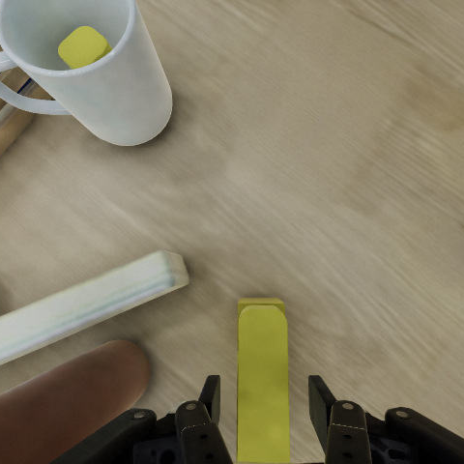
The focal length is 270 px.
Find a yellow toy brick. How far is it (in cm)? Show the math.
Location: (271, 353)
Opposite edges: (237, 380), (289, 380)
Size in the image = 289 − 237 = 52 px
Real size ≈ 2.9 cm
Depth = focal length × real size / size in the image = 270 × 2.9 / 52 = 15.1 cm
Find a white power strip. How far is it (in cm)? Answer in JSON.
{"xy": [2, 346], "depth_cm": 16.4}
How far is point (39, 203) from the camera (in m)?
0.23
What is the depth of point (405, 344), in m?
0.21
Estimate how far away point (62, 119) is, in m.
0.24
